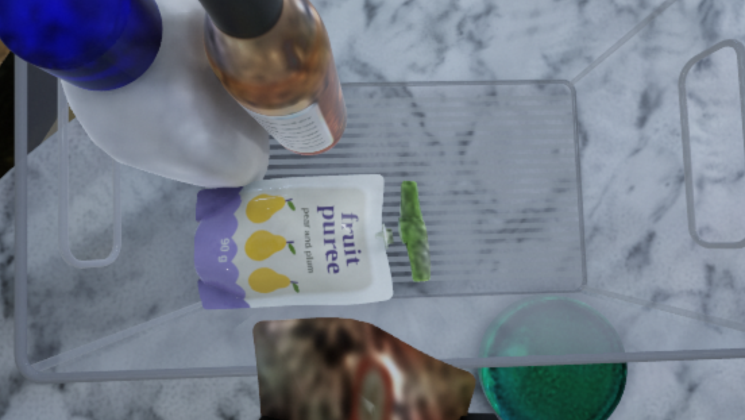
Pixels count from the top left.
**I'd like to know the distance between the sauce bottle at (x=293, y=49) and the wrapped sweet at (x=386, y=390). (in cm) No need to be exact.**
12 cm

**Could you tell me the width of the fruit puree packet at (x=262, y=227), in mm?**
76 mm

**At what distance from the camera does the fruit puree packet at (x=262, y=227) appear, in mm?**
208 mm

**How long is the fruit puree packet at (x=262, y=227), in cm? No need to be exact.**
11 cm

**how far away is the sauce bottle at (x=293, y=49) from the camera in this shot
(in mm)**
131 mm

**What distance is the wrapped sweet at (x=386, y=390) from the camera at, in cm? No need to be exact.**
6 cm

